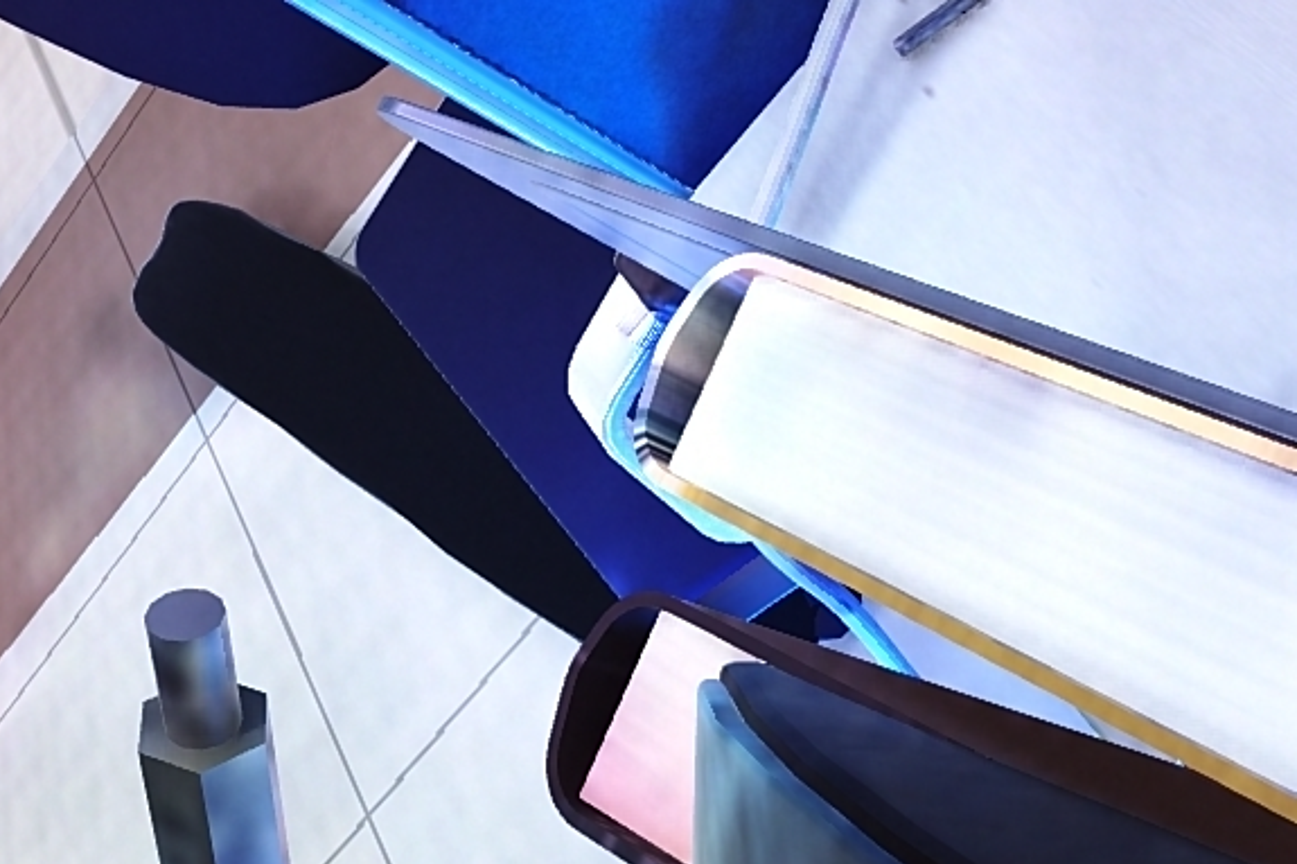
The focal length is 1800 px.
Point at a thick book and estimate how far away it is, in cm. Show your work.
Position in the image: (1083, 549)
Endpoints: (947, 639), (1088, 372)
Span in the image = √((1088 − 947)² + (639 − 372)²) = 302 px
Real span ≈ 2.4 cm
Depth = focal length × real span ÷ span in the image = 1800 × 2.4 ÷ 302 = 14.3 cm
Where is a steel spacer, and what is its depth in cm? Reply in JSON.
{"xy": [186, 777], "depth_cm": 6.8}
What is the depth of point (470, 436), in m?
1.519
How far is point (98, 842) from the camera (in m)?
1.964
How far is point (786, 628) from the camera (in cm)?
129.4
